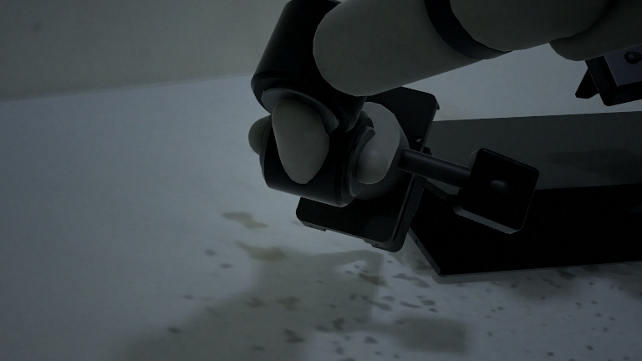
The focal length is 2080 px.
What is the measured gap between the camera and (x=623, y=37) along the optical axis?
0.99 meters

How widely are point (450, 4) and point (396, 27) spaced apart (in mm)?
51

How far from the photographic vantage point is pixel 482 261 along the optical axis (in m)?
1.42

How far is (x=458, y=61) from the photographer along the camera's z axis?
1064 millimetres

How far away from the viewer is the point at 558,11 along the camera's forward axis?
3.209 ft

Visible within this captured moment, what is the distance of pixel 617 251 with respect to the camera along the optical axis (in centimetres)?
145.1

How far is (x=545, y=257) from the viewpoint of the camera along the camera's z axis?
4.701 feet

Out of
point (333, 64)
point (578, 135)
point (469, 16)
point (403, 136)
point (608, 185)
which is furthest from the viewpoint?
point (578, 135)

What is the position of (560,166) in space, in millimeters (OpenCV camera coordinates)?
(169, -10, 1467)

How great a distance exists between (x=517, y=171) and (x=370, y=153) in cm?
12.5

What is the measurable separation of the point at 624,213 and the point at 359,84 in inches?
17.00

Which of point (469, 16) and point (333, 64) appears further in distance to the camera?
point (333, 64)

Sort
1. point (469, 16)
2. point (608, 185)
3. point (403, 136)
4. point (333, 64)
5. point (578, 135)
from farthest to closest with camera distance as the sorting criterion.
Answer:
point (578, 135) → point (608, 185) → point (403, 136) → point (333, 64) → point (469, 16)

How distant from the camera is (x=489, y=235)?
1454mm

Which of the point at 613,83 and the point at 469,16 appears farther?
the point at 613,83

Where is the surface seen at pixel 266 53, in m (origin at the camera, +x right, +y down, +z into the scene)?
(-0.031, -0.071, 1.172)

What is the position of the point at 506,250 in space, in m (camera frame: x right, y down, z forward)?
(0.128, 0.048, 1.437)

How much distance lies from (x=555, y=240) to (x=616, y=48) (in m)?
0.47

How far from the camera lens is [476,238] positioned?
1447mm

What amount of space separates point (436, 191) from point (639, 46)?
171 mm

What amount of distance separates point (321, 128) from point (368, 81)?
63mm

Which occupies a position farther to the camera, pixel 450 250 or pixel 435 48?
pixel 450 250

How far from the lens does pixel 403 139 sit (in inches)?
50.95
